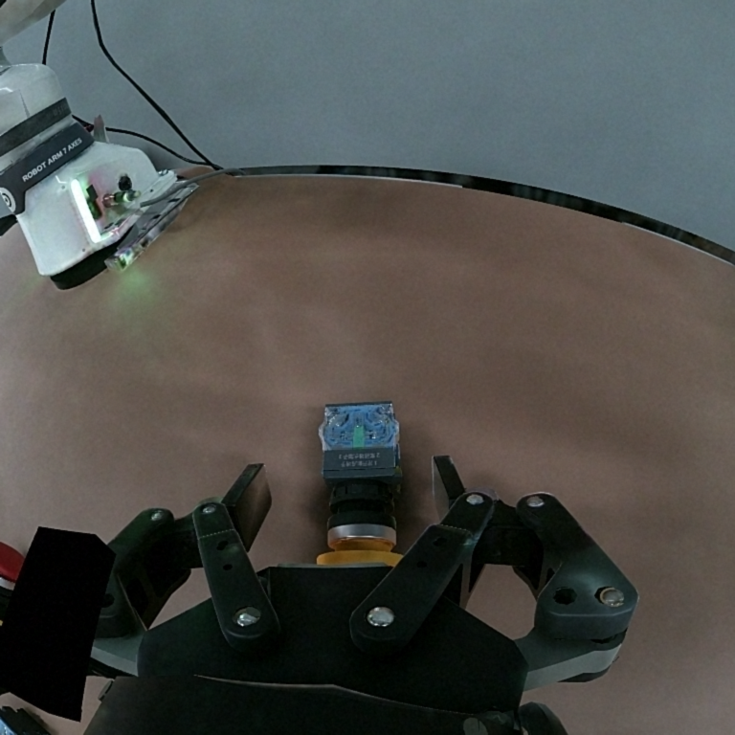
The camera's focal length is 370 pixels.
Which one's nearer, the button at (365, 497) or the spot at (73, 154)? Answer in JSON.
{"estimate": "button at (365, 497)"}
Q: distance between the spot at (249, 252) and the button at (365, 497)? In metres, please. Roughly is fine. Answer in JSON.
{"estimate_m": 0.26}
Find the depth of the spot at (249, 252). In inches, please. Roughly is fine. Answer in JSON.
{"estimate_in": 12}
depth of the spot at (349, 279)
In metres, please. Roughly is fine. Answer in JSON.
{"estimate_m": 0.28}
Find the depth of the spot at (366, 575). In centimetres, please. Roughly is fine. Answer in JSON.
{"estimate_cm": 8}
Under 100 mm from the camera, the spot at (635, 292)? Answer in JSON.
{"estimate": false}
